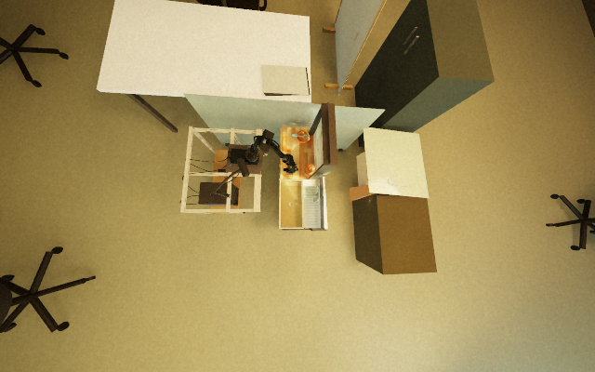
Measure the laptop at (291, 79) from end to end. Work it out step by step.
Physical size ≈ 30.8 cm
Edge pixels: (262, 79), (308, 79)
Size in pixels = 308 - 262 = 46 px
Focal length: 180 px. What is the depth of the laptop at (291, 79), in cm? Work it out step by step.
Distance from the camera = focal length · physical size / size in pixels = 180 · 30.8 / 46 = 120.5 cm
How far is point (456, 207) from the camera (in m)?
1.93
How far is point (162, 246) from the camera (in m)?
1.56
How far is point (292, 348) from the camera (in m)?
1.53
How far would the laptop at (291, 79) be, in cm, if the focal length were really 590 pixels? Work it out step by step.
Distance from the camera = focal length · physical size / size in pixels = 590 · 30.8 / 46 = 395.0 cm
